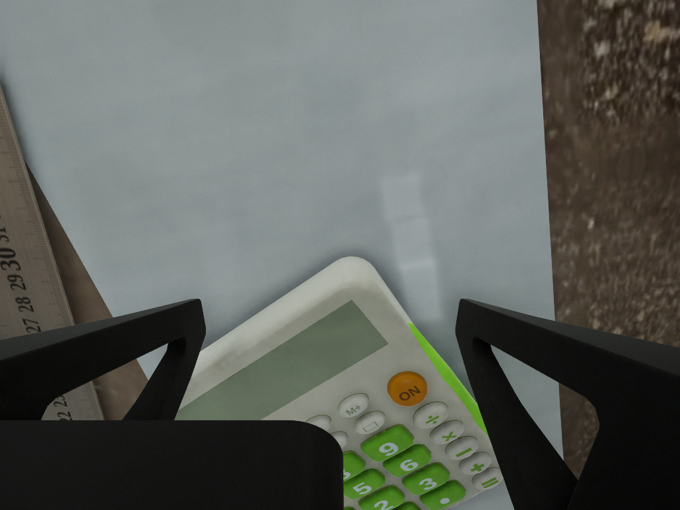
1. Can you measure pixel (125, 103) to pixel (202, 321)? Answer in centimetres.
Looks like 8.1 cm.
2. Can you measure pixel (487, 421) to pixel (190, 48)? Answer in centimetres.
Looks like 14.9 cm.
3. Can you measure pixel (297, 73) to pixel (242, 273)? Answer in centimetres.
Looks like 7.8 cm.
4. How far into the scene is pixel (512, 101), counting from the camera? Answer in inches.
4.6 in from the camera.
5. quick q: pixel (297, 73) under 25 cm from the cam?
Yes
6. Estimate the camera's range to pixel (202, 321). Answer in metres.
0.117 m or so.
